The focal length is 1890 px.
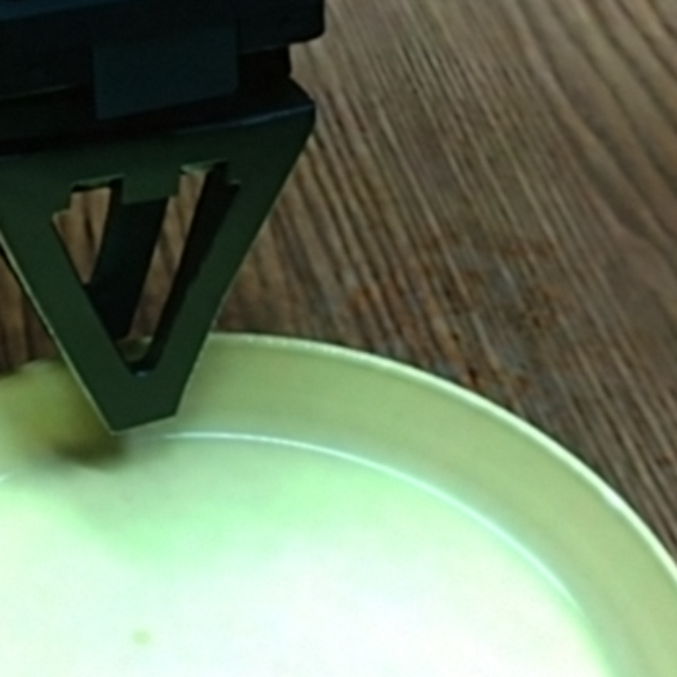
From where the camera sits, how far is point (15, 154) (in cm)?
33.2

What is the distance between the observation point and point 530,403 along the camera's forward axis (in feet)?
1.503

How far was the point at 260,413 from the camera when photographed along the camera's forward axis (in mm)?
409

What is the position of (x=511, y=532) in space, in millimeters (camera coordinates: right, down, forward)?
(36, 41, 398)

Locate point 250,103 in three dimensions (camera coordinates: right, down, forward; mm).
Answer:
(-16, -43, 353)

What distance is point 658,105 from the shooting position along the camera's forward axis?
1.844 feet

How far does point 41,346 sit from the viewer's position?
0.461 m

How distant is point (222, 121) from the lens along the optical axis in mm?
345

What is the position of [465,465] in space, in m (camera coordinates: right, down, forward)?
(0.027, 0.027, 0.402)

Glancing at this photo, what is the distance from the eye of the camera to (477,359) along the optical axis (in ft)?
1.539

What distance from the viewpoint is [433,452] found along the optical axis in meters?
0.405

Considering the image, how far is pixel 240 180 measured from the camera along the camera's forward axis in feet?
1.164
